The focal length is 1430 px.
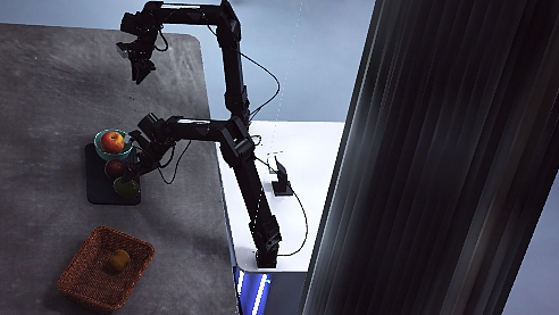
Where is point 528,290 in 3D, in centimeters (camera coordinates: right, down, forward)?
(95.0, 50.7, 547.1)

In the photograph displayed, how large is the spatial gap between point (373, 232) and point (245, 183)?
4.699ft

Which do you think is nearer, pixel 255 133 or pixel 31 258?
pixel 31 258

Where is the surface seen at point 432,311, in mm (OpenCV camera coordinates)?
(311, 312, 2918)

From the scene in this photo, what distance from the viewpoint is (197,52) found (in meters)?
5.001

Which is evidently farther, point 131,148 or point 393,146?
point 131,148

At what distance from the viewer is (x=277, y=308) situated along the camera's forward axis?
4.596 meters

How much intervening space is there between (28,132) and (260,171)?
2.451ft

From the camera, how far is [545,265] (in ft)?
18.344

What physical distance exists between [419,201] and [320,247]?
0.229 m

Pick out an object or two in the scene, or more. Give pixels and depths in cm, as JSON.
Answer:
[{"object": "green fruit", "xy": [130, 189], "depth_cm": 436.2}, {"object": "brown wicker basket", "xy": [124, 240], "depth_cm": 418.9}]

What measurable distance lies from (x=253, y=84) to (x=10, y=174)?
75.48 inches

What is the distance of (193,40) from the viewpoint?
198.86 inches

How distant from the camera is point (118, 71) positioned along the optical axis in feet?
15.927

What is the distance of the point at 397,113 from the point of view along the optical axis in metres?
2.508

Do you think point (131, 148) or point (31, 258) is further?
point (131, 148)

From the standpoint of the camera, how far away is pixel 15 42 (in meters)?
4.877

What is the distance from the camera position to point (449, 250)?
108.72 inches
